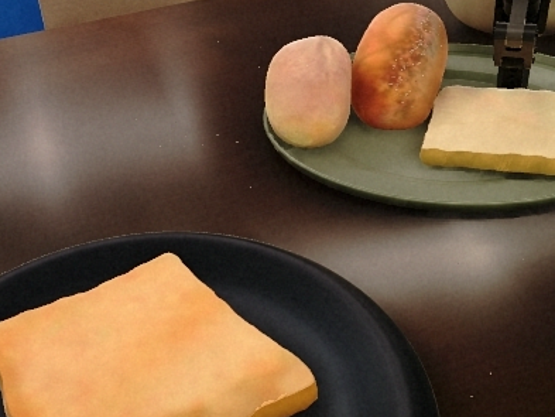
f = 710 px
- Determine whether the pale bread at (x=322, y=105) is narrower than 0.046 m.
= no
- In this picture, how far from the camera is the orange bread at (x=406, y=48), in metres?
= 0.510
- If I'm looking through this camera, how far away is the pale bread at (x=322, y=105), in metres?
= 0.485
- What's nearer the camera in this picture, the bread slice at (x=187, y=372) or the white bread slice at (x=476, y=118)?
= bread slice
